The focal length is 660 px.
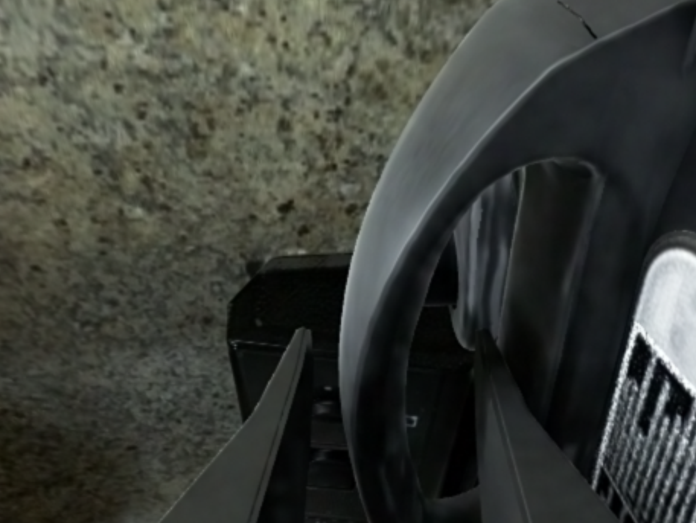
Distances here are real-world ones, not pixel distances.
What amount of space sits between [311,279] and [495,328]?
10.69 inches

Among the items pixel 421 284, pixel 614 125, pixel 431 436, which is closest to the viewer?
pixel 614 125

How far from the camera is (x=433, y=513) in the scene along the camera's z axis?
180 mm

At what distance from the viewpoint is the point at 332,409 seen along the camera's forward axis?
0.45m

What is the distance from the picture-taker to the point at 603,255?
11.3 cm

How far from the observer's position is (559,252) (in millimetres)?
121

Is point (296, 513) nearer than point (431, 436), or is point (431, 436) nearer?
point (296, 513)

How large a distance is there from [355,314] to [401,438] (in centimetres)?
3.6

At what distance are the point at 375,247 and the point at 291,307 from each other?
1.073ft

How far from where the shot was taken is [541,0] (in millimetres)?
108

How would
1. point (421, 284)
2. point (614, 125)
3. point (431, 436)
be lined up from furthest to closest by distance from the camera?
1. point (431, 436)
2. point (421, 284)
3. point (614, 125)

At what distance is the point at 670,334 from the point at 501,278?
8.3 centimetres

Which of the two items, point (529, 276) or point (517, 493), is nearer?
point (517, 493)

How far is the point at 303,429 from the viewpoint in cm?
14.3

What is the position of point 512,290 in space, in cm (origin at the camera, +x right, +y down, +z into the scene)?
(3.7, 0.7, 14.8)

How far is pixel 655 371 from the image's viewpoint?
111mm

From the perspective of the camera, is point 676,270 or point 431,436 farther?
point 431,436

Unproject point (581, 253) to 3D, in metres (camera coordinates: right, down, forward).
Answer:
(0.041, -0.001, 0.113)

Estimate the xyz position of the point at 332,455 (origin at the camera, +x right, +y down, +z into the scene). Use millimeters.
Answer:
(-11, 145, 504)

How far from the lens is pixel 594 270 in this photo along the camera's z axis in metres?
0.11

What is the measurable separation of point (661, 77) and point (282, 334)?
14.02 inches

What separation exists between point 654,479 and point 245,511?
0.07 m

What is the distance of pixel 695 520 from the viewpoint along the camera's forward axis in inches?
4.12
